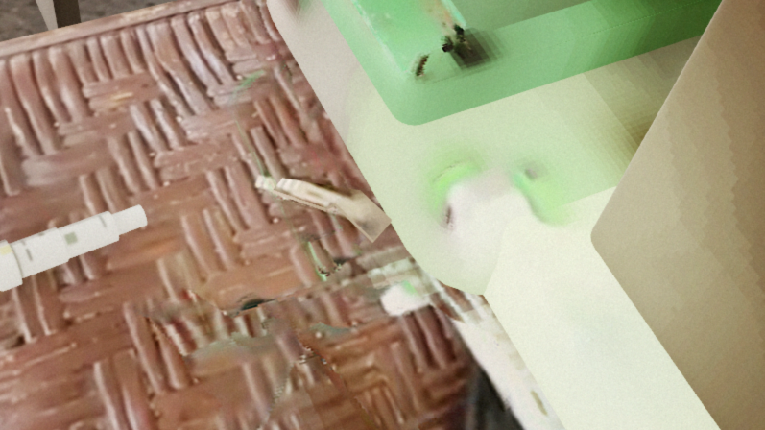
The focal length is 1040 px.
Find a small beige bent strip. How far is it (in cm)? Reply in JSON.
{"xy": [370, 221], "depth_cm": 39.3}
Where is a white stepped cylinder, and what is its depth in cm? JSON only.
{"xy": [39, 252], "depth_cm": 36.5}
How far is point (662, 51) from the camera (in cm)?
39.3
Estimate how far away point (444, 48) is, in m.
0.36
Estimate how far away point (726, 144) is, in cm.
27.2
